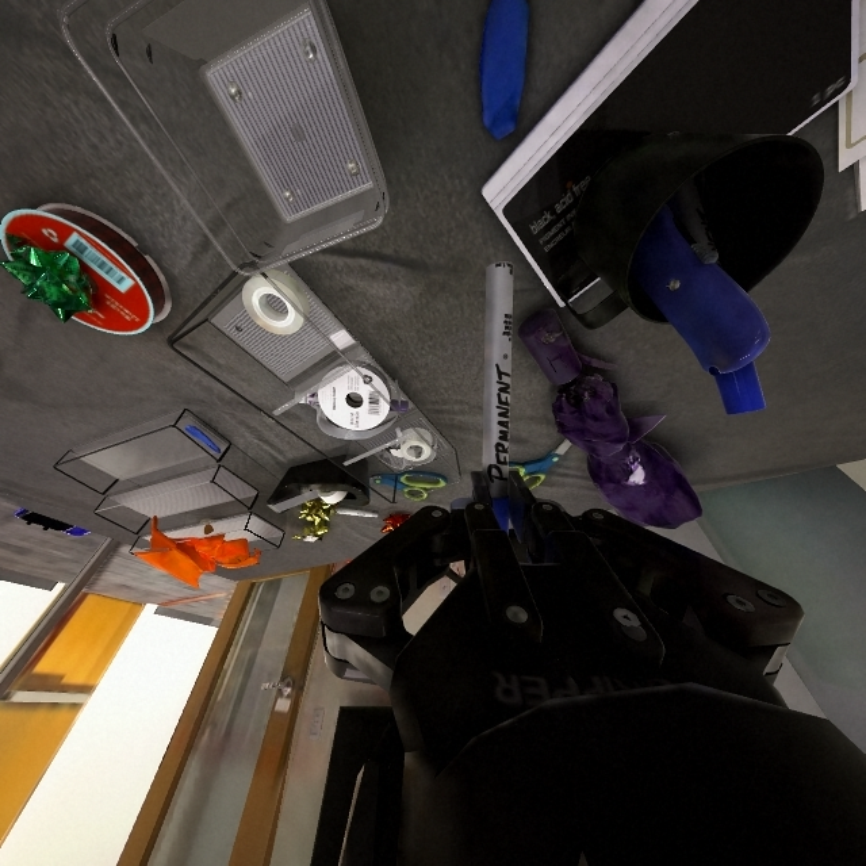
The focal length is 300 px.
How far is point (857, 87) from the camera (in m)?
0.188
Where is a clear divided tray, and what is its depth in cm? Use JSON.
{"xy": [183, 497], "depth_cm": 47.9}
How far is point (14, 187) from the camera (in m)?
0.230
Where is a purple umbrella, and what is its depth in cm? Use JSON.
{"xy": [646, 482], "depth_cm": 39.7}
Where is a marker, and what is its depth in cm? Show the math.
Position in the image: (504, 286)
Endpoints: (494, 497), (500, 261)
Apparent span = √((500 − 494)² + (497 − 261)²) = 236 px
True span ≈ 11.7 cm
Depth = focal length × true span / apparent span = 300 × 11.7 / 236 = 14.9 cm
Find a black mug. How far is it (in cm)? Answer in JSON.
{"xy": [753, 221], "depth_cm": 16.6}
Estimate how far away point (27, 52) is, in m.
0.182
